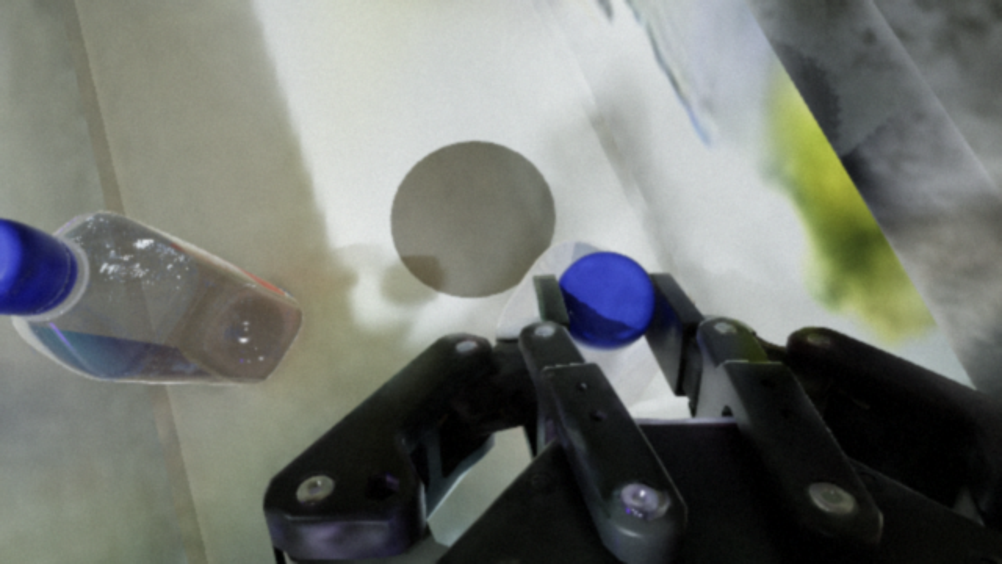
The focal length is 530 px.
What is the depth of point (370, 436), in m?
0.091
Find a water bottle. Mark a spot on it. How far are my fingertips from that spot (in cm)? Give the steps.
Where the fingertips would meet: pixel (599, 302), depth ≈ 17.2 cm
Water bottle: pixel (129, 270), depth ≈ 20.3 cm
Ahead = object depth - fingertip depth = 20.3 - 17.2 = 3.1 cm
Right of the fingertips ≈ -17.3 cm
Down from the fingertips ≈ -1.1 cm
Distance = sqrt(ahead^2 + right^2 + down^2) = sqrt(3.1^2 + (-17.3)^2 + (-1.1)^2) = 17.6 cm
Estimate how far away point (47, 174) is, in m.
0.324
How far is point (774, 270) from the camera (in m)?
0.239
